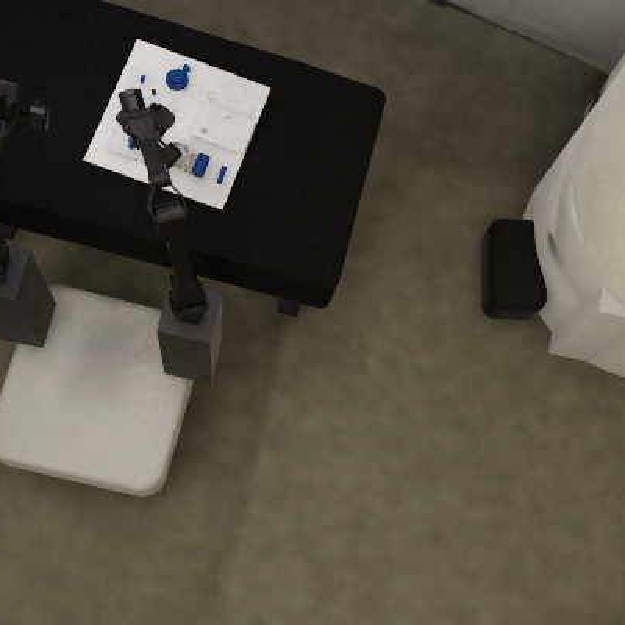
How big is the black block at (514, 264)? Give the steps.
Physical size ≈ 33.8 cm
Edges: (514, 218), (514, 320)
Size in the image = 320 - 218 = 102 px
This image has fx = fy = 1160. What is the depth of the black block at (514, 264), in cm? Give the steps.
Depth = focal length × physical size / size in the image = 1160 × 33.8 / 102 = 384.4 cm
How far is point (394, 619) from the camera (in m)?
3.629
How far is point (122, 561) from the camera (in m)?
3.528
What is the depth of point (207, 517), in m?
3.607
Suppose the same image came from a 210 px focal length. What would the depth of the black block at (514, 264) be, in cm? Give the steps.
Depth = focal length × physical size / size in the image = 210 × 33.8 / 102 = 69.6 cm
